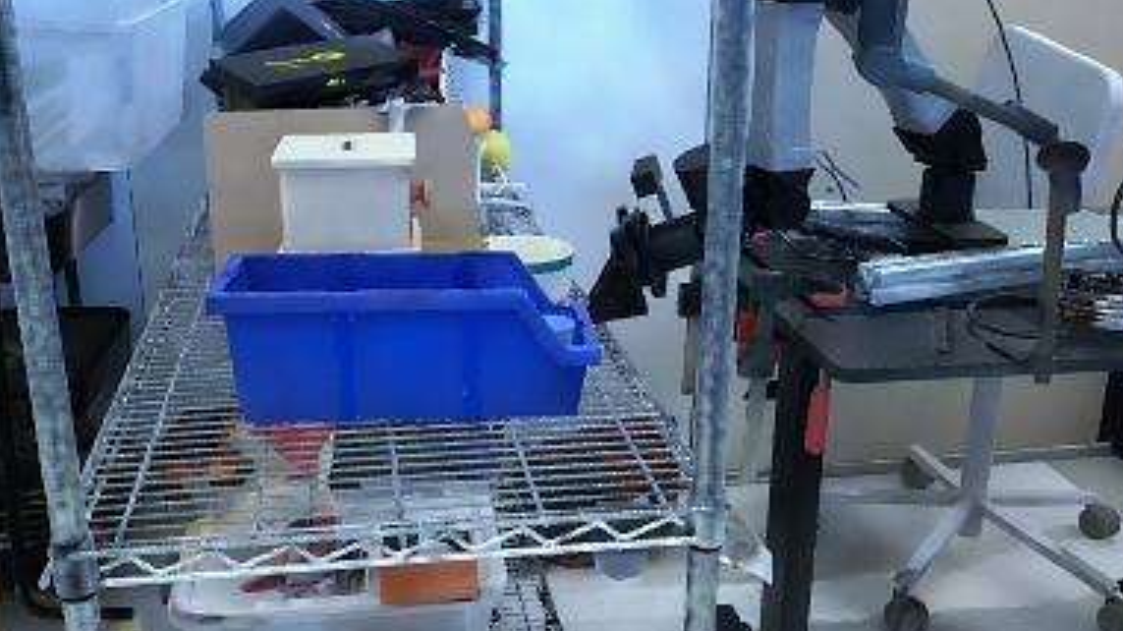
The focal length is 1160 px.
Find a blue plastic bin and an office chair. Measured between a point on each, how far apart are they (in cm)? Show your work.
Blue plastic bin: at (290, 355), depth ≈ 106.9 cm
Office chair: at (1094, 517), depth ≈ 227.6 cm
Offset in the image plane ≈ 139.8 cm
Depth offset = 227.6 - 106.9 = 120.7 cm
Straight-line distance = sqrt(offset in the image plane^2 + depth offset^2) = sqrt(139.8^2 + 120.7^2) = 184.7 cm
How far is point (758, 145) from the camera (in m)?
1.285
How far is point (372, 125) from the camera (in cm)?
160.8
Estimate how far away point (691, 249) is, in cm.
128.8
